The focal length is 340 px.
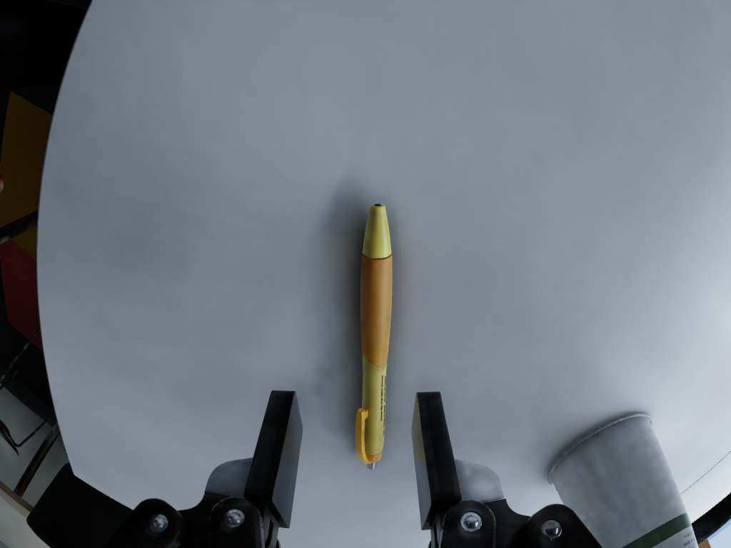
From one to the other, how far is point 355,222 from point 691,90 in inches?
5.80

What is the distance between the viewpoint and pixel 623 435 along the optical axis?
150 millimetres

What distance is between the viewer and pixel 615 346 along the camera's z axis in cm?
13.3

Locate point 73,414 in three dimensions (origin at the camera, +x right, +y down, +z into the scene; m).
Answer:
(-0.221, 0.107, 0.176)

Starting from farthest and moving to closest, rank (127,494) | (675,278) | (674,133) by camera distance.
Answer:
(127,494)
(675,278)
(674,133)

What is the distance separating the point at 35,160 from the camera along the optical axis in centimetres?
75.0

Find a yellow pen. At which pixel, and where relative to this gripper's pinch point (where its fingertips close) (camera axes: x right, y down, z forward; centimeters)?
(380, 311), offset (0.8, -3.1, 0.7)

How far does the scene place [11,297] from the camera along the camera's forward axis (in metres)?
1.025

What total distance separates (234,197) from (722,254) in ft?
0.754

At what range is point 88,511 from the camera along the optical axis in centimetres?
68.8

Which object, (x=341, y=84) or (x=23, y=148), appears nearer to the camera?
(x=341, y=84)

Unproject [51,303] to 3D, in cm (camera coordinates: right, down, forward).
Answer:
(-16.8, 1.6, 12.8)

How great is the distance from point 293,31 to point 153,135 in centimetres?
5.7

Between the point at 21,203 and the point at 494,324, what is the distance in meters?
1.569

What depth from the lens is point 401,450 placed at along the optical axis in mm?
165

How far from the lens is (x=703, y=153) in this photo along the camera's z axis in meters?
0.088

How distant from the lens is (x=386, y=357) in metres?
0.123
